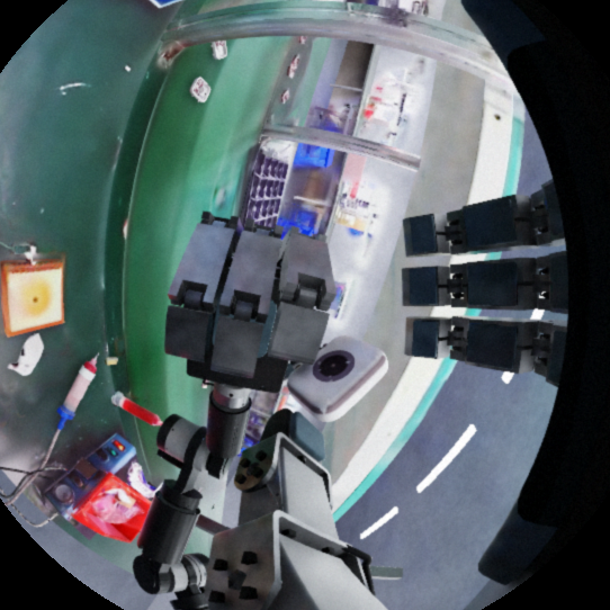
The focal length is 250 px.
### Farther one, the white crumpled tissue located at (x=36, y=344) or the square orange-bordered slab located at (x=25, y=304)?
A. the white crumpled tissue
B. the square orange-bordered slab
A

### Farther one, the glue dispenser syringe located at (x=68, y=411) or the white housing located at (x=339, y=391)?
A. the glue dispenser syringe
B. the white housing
A

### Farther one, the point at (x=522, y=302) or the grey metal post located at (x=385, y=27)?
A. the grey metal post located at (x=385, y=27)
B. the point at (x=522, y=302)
A

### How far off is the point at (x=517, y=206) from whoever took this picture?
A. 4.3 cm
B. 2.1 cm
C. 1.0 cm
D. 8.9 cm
D

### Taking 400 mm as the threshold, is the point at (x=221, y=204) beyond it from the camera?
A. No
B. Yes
B

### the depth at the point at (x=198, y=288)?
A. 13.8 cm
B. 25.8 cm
A

